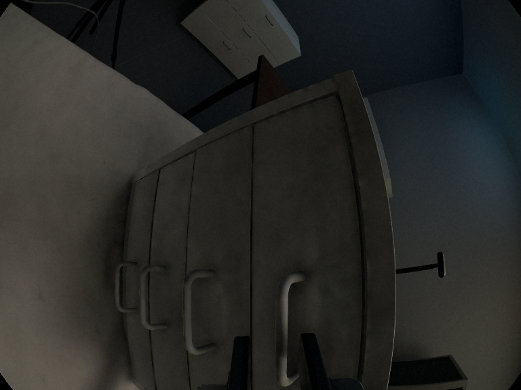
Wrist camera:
Prompt: aim check on the spot at pixel (343, 193), tolerance 4.1 cm
Response: No

Prompt: Find: distance between gripper tips and the spot at pixel (76, 163). Measure in centimeters.
Response: 34.0

Prompt: What vertical jog, in the tool frame, puts the fingertips in line with the spot at pixel (56, 170)? Measure in centimeters.
Response: 8.6 up

Prompt: In the approach direction, what's the distance between the fingertips and the spot at pixel (343, 193)? Measure in centimeters.
Response: 5.0

